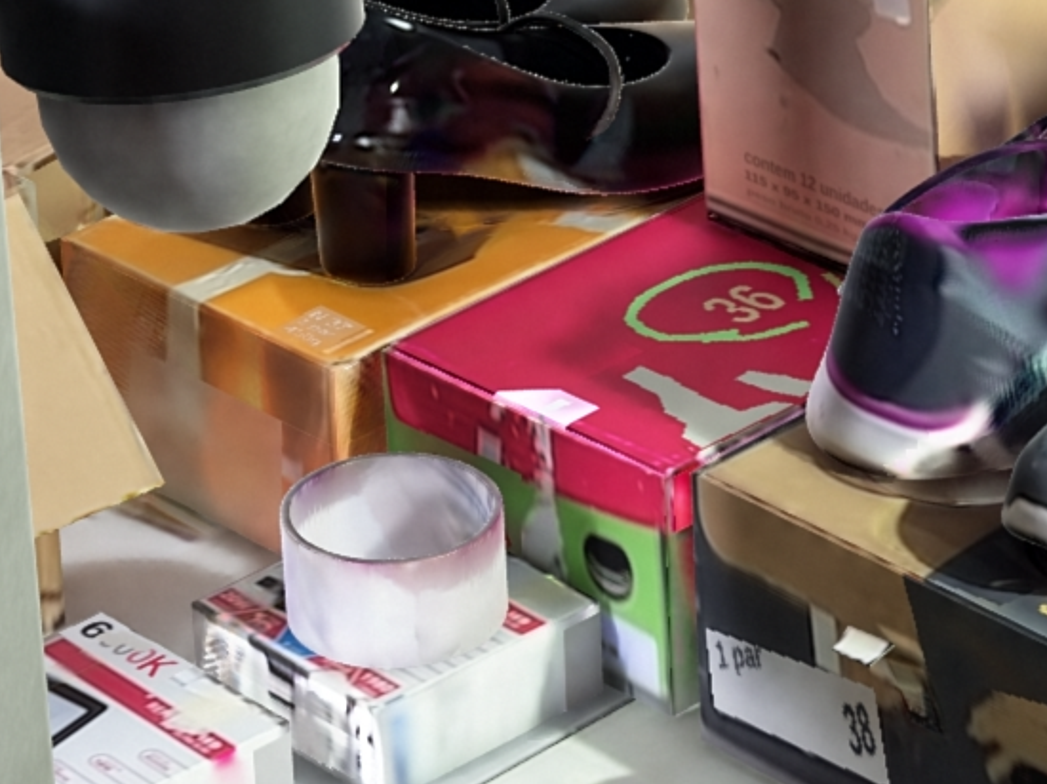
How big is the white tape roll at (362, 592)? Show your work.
Actual span ≈ 7.8 cm
Edge pixels: (283, 568), (504, 552)
Span in pixels = √((504 - 283)² + (568 - 552)²) = 222 px
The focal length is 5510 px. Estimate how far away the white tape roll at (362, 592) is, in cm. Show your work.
Distance from the camera = focal length × actual span / span in pixels = 5510 × 7.8 / 222 = 193.6 cm
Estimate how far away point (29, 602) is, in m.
1.577
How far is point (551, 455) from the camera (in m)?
1.984
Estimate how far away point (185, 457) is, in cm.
212.4
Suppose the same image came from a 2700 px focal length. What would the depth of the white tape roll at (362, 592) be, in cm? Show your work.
Distance from the camera = focal length × actual span / span in pixels = 2700 × 7.8 / 222 = 94.9 cm
